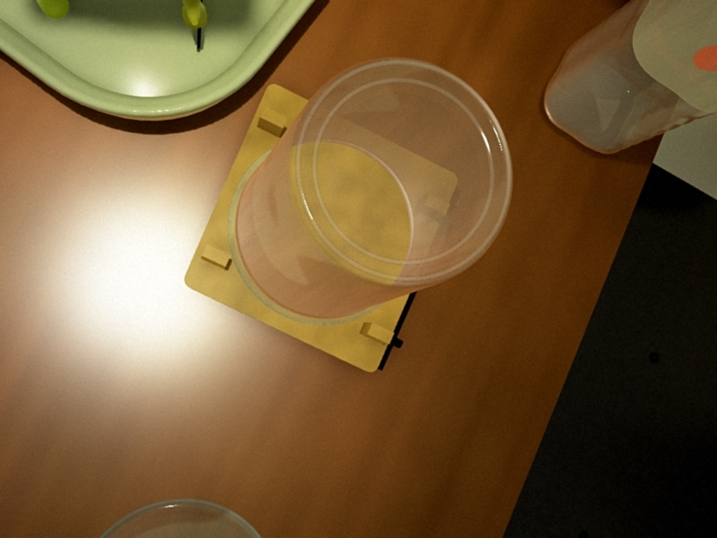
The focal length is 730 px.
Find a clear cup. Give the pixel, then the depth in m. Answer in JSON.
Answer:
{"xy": [435, 165], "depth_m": 0.224}

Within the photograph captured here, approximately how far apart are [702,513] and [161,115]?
0.622 meters

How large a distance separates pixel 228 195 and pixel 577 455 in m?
0.452

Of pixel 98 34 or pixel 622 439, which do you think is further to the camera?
pixel 622 439

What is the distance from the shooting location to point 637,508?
0.670 meters

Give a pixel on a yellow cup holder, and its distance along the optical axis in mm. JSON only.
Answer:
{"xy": [267, 126], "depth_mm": 353}

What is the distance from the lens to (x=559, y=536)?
652 millimetres

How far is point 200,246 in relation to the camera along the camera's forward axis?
1.154 feet

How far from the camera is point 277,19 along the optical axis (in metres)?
0.345

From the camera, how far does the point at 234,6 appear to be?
0.345m

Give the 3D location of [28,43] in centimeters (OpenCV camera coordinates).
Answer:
(-14.7, -10.1, 32.5)

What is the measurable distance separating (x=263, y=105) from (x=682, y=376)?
516 millimetres

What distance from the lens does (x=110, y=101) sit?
1.059 ft

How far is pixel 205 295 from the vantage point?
13.81 inches

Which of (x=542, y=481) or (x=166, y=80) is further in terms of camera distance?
(x=542, y=481)

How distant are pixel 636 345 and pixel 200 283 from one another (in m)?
0.476

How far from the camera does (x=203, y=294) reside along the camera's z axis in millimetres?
353

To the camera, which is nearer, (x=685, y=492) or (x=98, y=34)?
(x=98, y=34)

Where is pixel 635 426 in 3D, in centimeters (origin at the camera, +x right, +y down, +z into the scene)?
(25.7, 14.7, 67.6)
